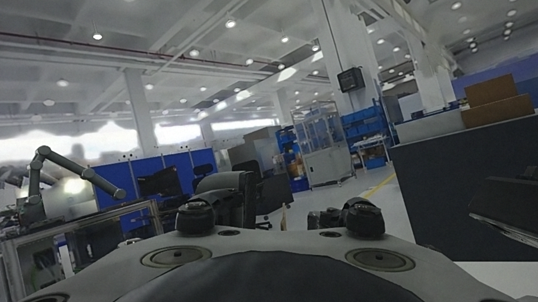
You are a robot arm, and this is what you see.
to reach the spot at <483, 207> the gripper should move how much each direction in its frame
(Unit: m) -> 0.135 m to the right, 0.004 m up and 0.035 m forward
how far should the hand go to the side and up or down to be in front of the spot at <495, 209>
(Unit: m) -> 0.136 m to the right and 0.004 m up
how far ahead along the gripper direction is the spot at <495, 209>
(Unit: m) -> 0.025 m
